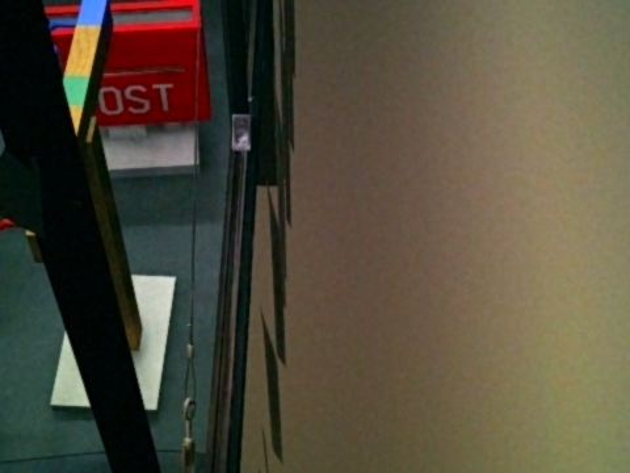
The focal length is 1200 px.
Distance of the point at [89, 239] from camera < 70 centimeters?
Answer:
yes
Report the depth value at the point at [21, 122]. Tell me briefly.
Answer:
From the lens, the point at [21, 122] is about 41 centimeters away.
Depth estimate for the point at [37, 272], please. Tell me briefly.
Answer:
The distance from the camera to the point at [37, 272] is 122 centimeters.
